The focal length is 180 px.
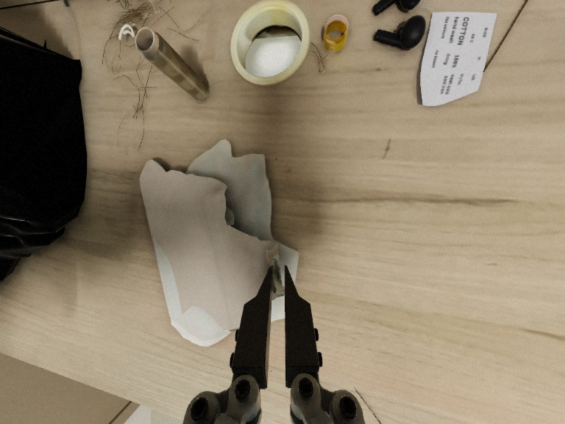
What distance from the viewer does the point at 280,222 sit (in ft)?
0.567

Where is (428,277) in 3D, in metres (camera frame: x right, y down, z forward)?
(0.120, 0.054, 0.151)

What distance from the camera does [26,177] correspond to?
6.49 inches

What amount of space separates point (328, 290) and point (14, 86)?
0.327 metres

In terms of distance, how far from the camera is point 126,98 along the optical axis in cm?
19.9

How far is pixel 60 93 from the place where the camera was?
19.3 centimetres

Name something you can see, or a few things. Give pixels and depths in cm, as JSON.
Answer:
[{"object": "cream ring", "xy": [276, 13], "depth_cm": 16.8}, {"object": "white label", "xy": [449, 41], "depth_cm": 13.8}, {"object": "black earbud", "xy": [413, 37], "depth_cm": 13.2}, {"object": "amber yellow ring", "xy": [337, 19], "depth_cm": 14.5}]

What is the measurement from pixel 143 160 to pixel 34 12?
23.2 cm

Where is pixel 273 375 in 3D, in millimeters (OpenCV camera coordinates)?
(-9, 163, 183)

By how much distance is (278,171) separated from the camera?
171mm

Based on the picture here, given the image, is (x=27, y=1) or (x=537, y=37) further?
(x=27, y=1)

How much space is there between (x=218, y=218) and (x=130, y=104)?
0.551 feet

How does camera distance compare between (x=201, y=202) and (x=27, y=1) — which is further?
(x=27, y=1)

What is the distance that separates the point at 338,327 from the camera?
0.168 metres

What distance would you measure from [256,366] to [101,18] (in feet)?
1.156

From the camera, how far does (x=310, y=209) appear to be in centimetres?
16.7

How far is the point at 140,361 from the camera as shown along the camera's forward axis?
0.215 metres
